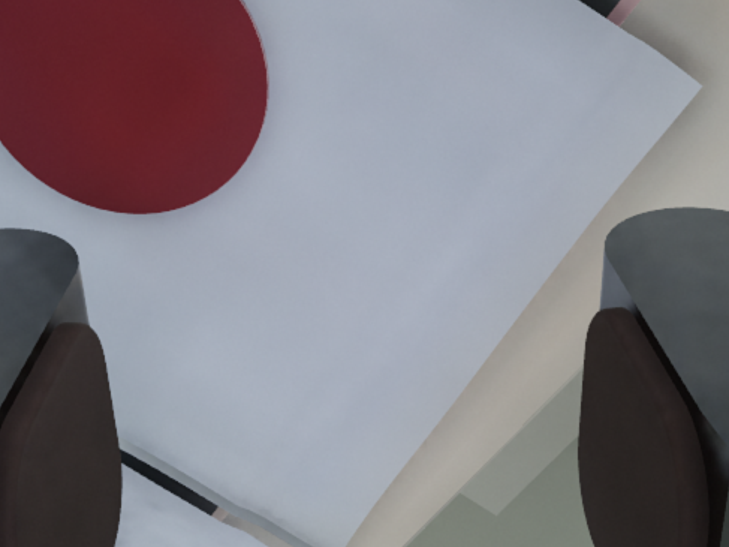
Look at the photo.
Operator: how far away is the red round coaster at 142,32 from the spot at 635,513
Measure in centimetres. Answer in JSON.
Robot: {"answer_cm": 25.6}
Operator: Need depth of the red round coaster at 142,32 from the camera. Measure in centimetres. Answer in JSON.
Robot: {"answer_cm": 34.4}
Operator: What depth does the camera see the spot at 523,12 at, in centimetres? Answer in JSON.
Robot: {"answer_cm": 32.5}
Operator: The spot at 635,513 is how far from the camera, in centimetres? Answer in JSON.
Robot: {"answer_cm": 12.1}
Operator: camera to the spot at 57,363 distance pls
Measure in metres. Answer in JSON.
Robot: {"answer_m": 0.121}
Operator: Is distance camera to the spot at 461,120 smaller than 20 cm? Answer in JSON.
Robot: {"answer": false}
